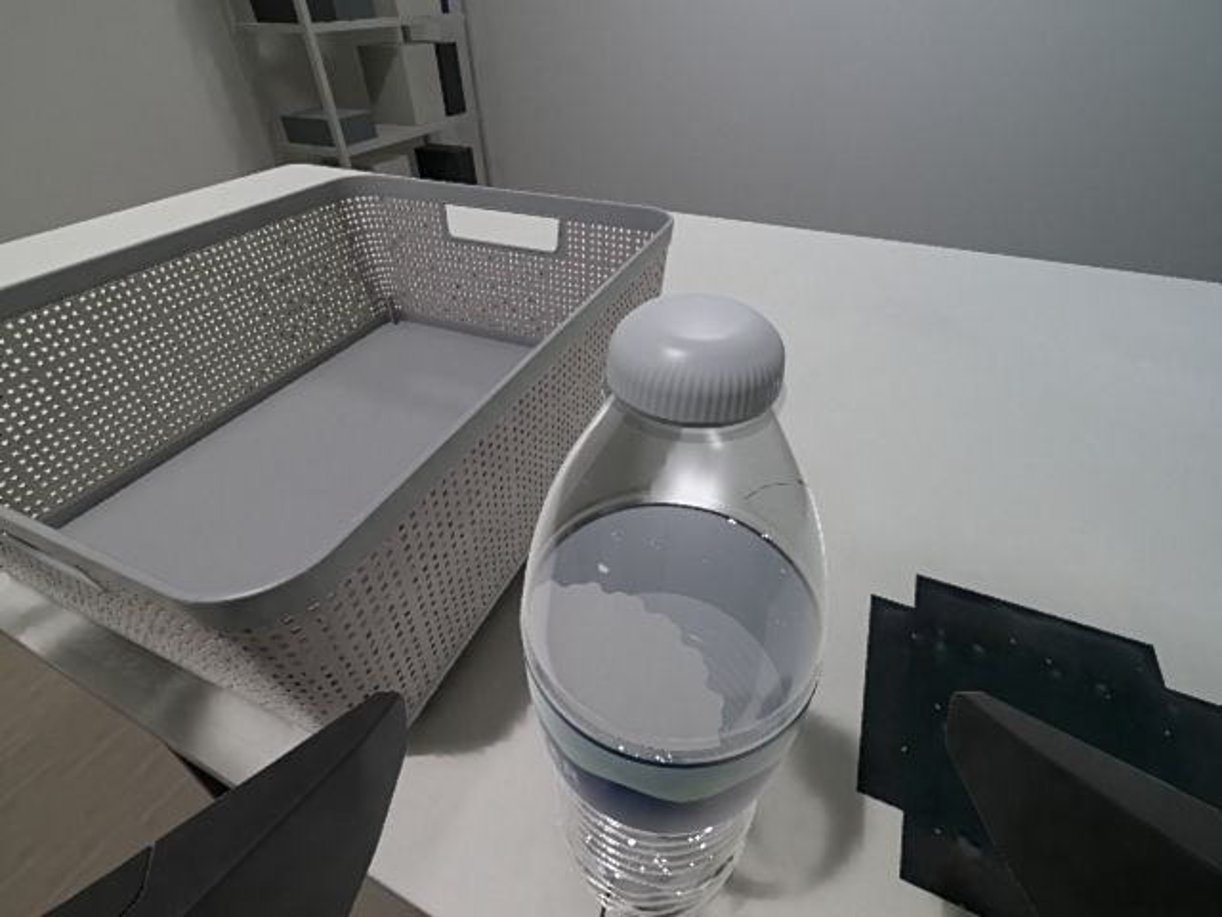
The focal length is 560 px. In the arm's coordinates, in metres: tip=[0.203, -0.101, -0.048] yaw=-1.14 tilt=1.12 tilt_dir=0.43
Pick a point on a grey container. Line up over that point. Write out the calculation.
Grey container: at (388, 543)
Going straight down, the gripper lands at: (672, 750)
Error right in the image ≈ -0.081 m
Error up in the image ≈ 0.077 m
Image right, in the arm's axes = (cos(yaw), sin(yaw)) = (cos(-1.14), sin(-1.14)) = (0.418, -0.909)
Image up, in the arm's axes = (-sin(yaw), cos(yaw)) = (0.909, 0.418)
Move = error right × image right + error up × image up = -0.081 × (0.418, -0.909) + 0.077 × (0.909, 0.418) = (0.036, 0.106) m
Goal = tip + move = (0.203, -0.101) + (0.036, 0.106) = (0.239, 0.005) m
Length of the move = √(0.036² + 0.106²) = 0.112 m
Lined up to begin with (within 0.02 m)? 0.112 ≥ 0.02, so no
